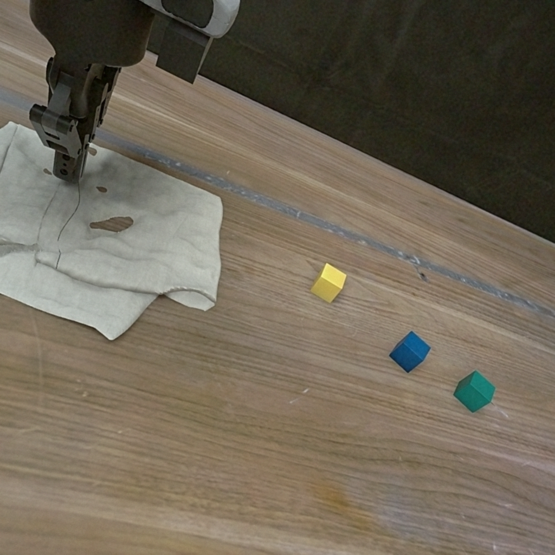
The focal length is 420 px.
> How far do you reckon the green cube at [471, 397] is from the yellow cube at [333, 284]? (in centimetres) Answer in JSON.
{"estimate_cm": 17.4}
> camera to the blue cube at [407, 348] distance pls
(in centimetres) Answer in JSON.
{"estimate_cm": 40.1}
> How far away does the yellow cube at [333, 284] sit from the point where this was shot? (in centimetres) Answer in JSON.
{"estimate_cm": 41.6}
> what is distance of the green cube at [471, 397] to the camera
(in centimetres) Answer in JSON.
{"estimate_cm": 40.8}
